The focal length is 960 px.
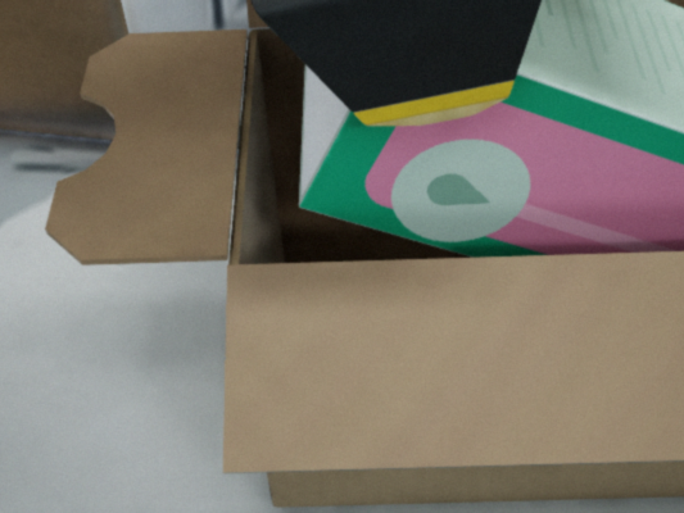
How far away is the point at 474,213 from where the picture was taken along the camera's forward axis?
278mm

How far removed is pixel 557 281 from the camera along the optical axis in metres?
0.253

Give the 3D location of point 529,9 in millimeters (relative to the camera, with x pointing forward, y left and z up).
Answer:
(193, -38, 49)

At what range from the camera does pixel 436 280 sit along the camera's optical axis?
255 millimetres

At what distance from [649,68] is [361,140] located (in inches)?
3.31

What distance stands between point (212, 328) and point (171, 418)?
4.7 cm

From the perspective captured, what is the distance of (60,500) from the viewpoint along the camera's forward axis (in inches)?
14.57

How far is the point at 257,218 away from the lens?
31.4cm

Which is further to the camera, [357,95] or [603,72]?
[603,72]

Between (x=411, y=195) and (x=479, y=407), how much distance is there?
6.4cm

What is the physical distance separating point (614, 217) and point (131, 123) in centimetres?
14.8

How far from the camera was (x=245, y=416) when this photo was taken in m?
0.243

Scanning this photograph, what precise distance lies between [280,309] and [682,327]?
10.4cm

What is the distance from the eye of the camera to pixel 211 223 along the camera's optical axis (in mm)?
269

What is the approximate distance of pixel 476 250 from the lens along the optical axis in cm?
28.9

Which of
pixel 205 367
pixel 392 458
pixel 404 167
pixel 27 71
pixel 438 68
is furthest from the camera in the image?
pixel 27 71

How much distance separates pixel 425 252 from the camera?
0.419 metres

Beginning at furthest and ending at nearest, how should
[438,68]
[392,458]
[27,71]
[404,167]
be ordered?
[27,71]
[404,167]
[392,458]
[438,68]

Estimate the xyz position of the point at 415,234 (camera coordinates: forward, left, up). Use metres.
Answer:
(0.284, -0.022, 0.007)

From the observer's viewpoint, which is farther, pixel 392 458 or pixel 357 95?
pixel 392 458

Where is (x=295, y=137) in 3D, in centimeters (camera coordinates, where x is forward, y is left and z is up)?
(36.7, 1.8, 4.5)

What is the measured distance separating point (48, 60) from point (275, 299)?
25.8 cm

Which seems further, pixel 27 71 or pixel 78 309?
pixel 27 71
